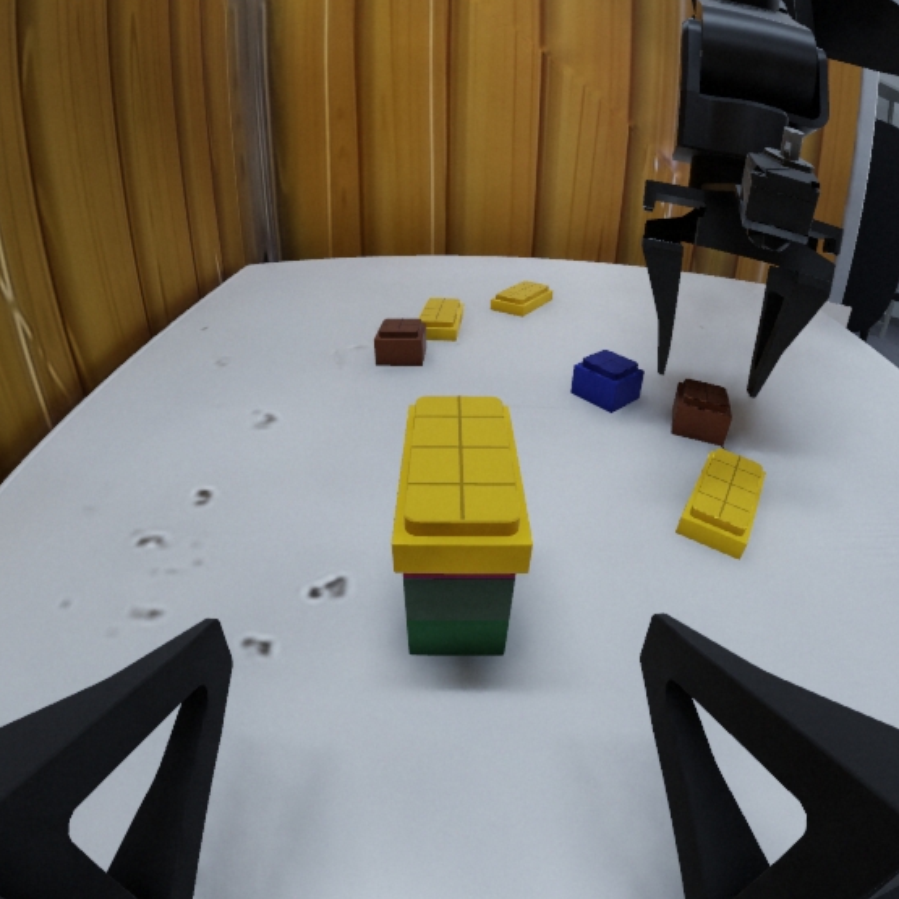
### What distance along the pointing axis separates the jaws from the yellow flat brick at (472, 517), in m? Just the number.
0.020

### What distance along the pointing axis separates the jaws from the brown square brick at (698, 421), in m? Just the number.
0.173

### What distance along the pointing axis separates the jaws from the blue square brick at (606, 379), in m? Just the number.
0.204

### What distance along the pointing axis separates the jaws from pixel (551, 514), in m? Just the number.
0.115

